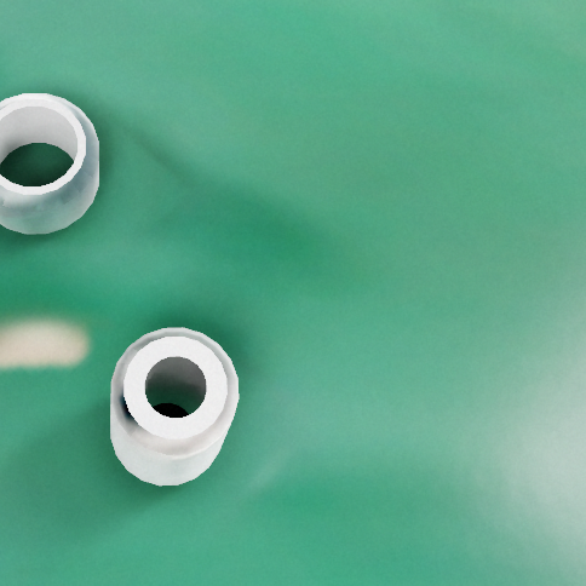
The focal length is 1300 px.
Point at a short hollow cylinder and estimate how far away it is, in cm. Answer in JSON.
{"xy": [47, 206], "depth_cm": 33.3}
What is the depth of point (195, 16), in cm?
38.6
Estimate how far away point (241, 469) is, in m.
0.33
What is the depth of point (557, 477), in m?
0.34
